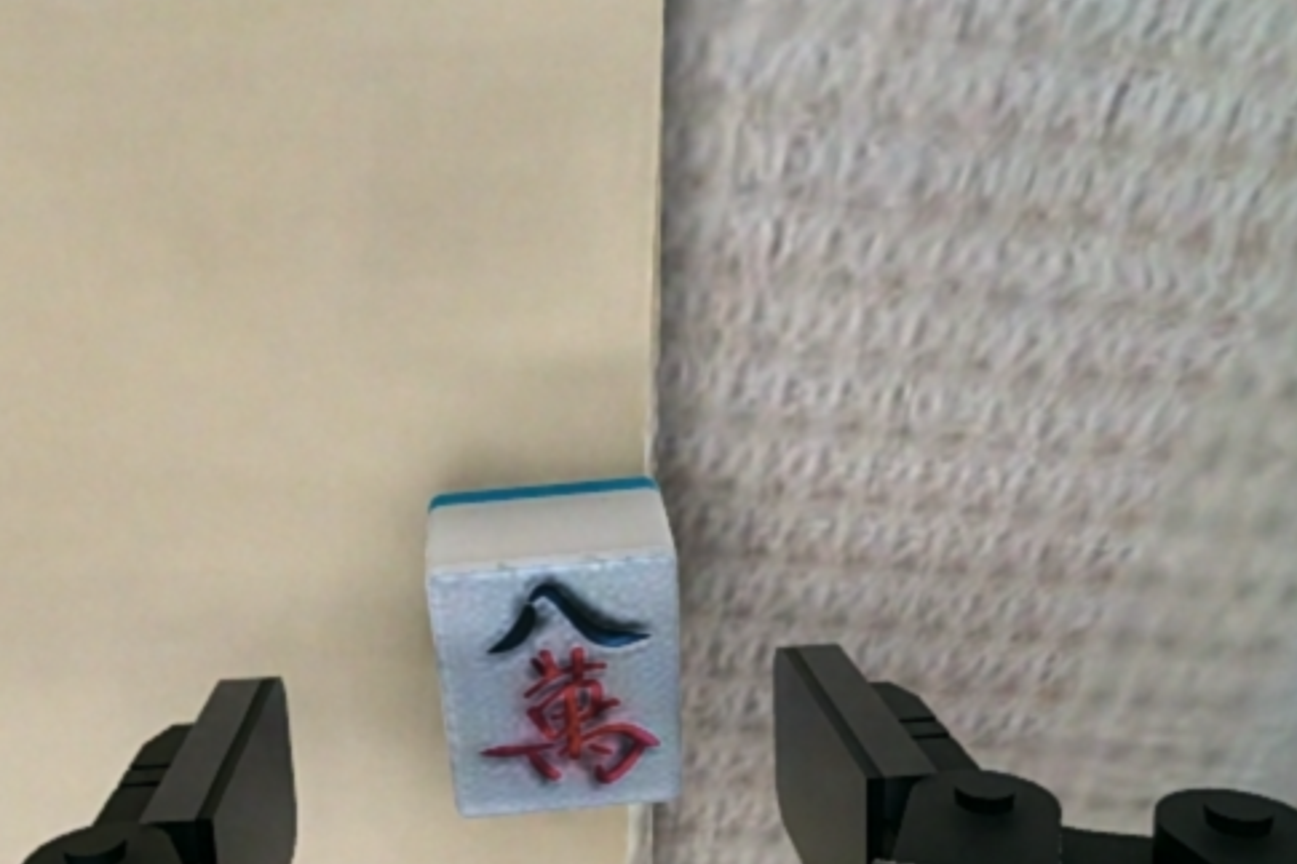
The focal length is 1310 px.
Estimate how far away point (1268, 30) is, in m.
0.17
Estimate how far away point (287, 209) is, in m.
0.16
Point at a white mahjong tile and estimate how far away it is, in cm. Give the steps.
Location: (578, 715)
Edges: (543, 484), (571, 810)
Apparent span = √((571 − 543)² + (810 − 484)²) = 327 px
Physical span ≈ 4.6 cm
Depth = focal length × physical span / apparent span = 1310 × 4.6 / 327 = 18.4 cm
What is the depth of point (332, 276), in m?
0.17
